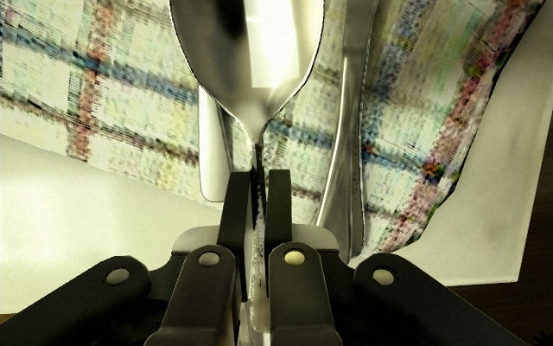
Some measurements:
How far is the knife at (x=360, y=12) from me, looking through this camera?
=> Roughly 0.15 metres.
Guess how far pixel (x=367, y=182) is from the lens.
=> Somewhere near 0.19 metres.
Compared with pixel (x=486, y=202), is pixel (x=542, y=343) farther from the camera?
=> yes
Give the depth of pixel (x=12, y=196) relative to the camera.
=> Somewhere near 0.19 metres.
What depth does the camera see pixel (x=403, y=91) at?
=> It's 0.17 metres away.
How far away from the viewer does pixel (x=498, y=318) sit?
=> Roughly 1.38 metres from the viewpoint.
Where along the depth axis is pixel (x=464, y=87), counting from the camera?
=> Maybe 0.17 metres.
